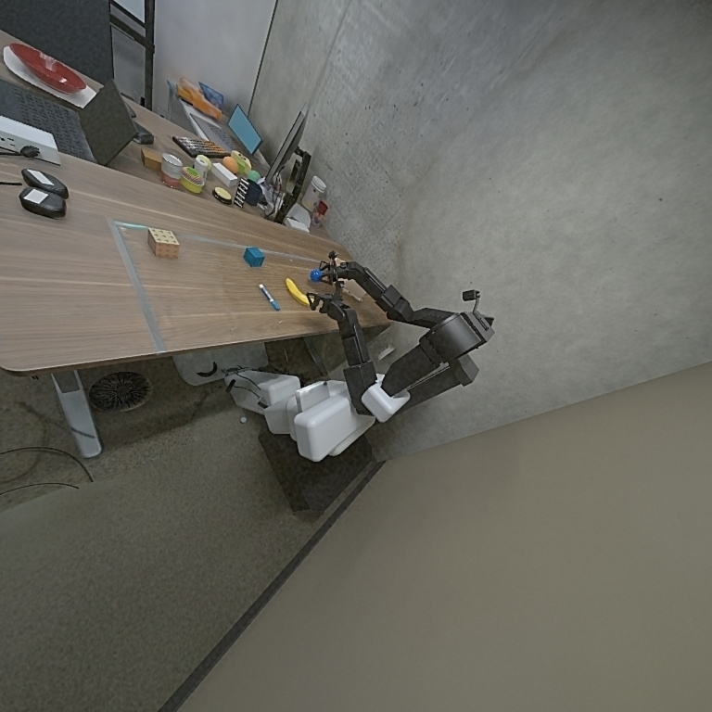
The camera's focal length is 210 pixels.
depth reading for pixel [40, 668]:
66.0 centimeters
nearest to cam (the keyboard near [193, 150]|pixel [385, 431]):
the keyboard near [193, 150]
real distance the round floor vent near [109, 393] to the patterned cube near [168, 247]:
90.9 centimeters
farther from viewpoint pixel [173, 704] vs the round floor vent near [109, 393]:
the round floor vent near [109, 393]
